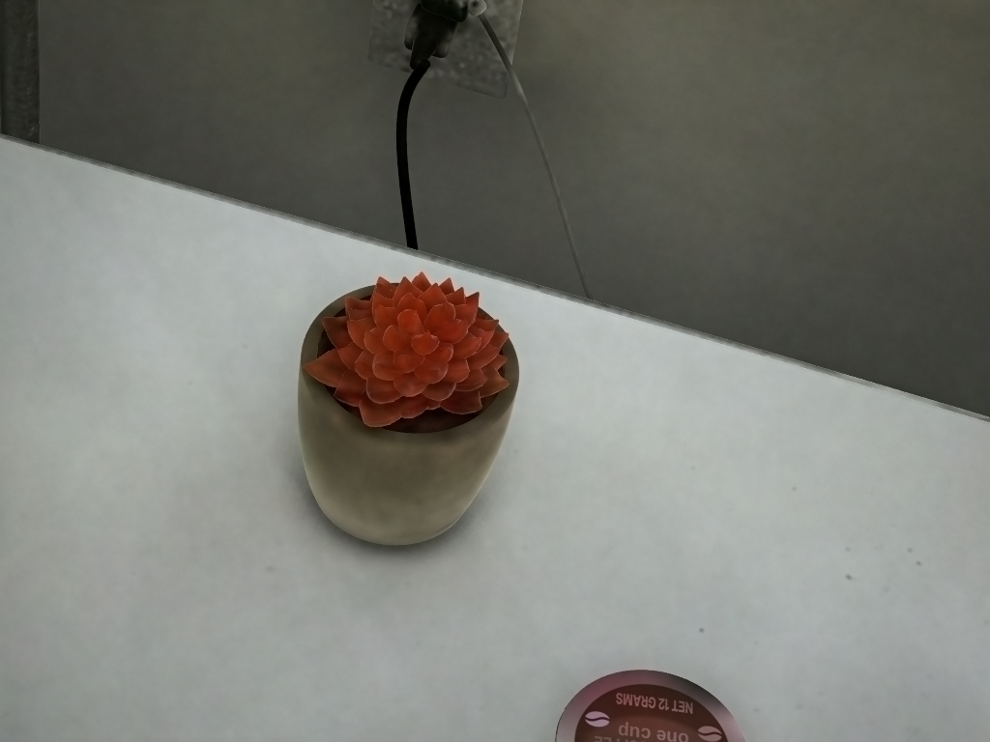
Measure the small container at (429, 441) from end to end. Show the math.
Real size: about 7.7 cm
Opposite edges: (408, 280), (408, 544)
Apparent size = 544 - 280 = 264 px
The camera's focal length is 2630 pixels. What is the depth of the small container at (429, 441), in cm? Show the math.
Distance from the camera = focal length * real size / apparent size = 2630 * 7.7 / 264 = 76.7 cm
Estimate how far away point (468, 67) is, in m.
1.295
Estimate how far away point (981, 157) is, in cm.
125.4
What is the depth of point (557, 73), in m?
1.288
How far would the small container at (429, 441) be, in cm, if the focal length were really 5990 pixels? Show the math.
Distance from the camera = focal length * real size / apparent size = 5990 * 7.7 / 264 = 174.7 cm
